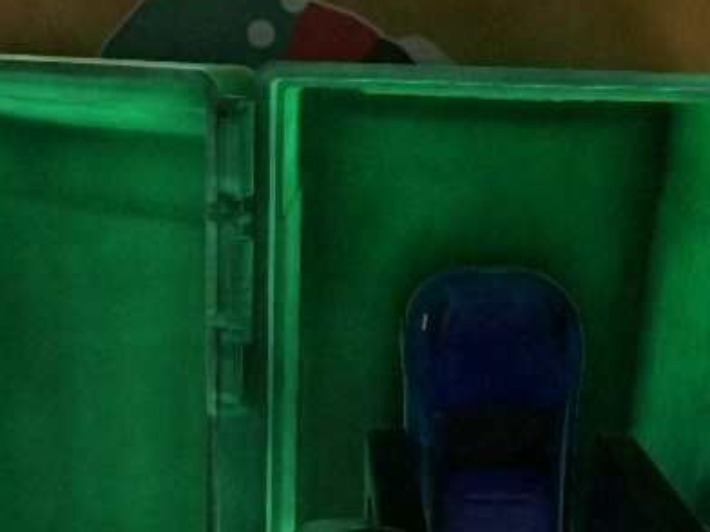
<question>What's the depth of point (x=151, y=230) in this frame in centimetres? No need to be exact. Tell me briefly.</question>
<answer>It's roughly 18 cm from the lens.</answer>
<question>What's the depth of point (x=142, y=194) in this frame in centimetres? No need to be exact. Tell me briefly.</question>
<answer>It's roughly 18 cm from the lens.</answer>
<question>What's the depth of point (x=91, y=136) in this frame in centimetres? No need to be exact. Tell me briefly.</question>
<answer>It's roughly 18 cm from the lens.</answer>
<question>What's the depth of point (x=86, y=393) in this frame in centimetres? No need to be exact. Tell me briefly.</question>
<answer>It's roughly 20 cm from the lens.</answer>
<question>What's the depth of point (x=533, y=176) in this frame in centimetres? No need to be exact. Tell me briefly.</question>
<answer>It's roughly 19 cm from the lens.</answer>
<question>What's the depth of point (x=538, y=47) in this frame in centimetres? No need to be exact. Tell me briefly.</question>
<answer>It's roughly 19 cm from the lens.</answer>
